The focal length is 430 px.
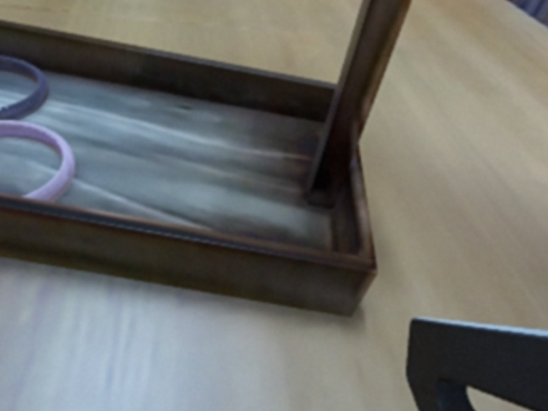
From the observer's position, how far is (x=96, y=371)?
0.146 metres

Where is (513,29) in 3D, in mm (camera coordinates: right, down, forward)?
(281, -208, 546)

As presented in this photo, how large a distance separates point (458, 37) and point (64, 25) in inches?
15.57

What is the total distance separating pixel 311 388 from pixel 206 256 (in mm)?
63

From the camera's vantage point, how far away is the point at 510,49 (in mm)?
489

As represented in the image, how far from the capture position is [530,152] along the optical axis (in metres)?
0.326

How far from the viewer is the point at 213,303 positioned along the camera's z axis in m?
0.177

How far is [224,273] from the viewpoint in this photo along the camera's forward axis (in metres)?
0.169

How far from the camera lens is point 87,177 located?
0.206 meters

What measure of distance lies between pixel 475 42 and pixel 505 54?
0.107 ft

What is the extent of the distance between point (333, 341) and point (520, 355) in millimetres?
122

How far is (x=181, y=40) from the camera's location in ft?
1.166

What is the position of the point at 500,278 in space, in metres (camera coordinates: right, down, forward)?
(0.112, 0.038, 0.223)

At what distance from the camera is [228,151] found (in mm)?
244

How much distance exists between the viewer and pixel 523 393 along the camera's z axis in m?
0.059

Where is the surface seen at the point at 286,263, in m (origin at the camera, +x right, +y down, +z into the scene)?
(0.003, 0.023, 0.163)
